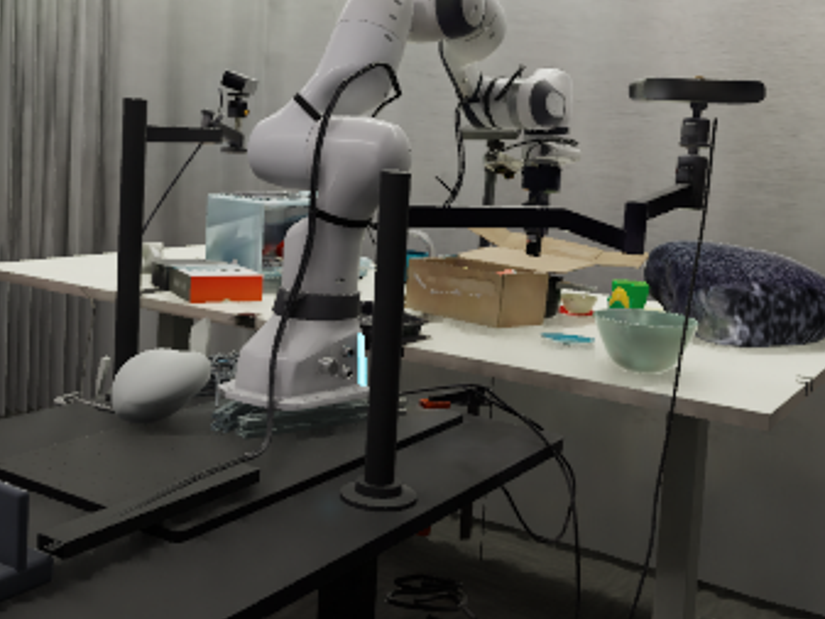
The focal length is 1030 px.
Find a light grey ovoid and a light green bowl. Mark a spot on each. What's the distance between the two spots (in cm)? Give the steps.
Light grey ovoid: at (165, 382), depth ≈ 132.7 cm
Light green bowl: at (620, 329), depth ≈ 163.9 cm
Offset in the image plane ≈ 67.4 cm
Depth offset = 163.9 − 132.7 = 31.2 cm
Straight-line distance = √(offset in the image plane² + depth offset²) = √(67.4² + 31.2²) = 74.3 cm
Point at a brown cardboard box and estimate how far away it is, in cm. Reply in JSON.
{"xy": [561, 255], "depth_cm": 223.2}
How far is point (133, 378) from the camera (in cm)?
135.1
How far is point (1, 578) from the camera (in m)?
0.872
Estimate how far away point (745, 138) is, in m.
2.579
